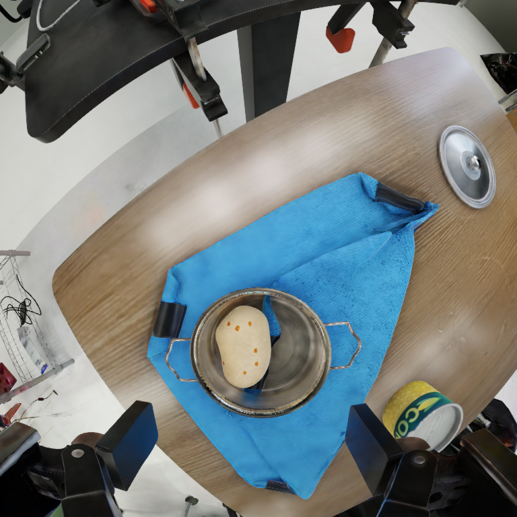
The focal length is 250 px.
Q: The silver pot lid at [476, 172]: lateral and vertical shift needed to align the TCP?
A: right: 9.8 inches, then up: 6.6 inches
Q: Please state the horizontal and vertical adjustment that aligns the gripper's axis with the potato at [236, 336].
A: left: 0.5 inches, then up: 0.7 inches
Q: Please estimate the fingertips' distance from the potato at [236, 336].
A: 2.5 inches
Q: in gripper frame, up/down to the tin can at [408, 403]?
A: down: 2.4 inches
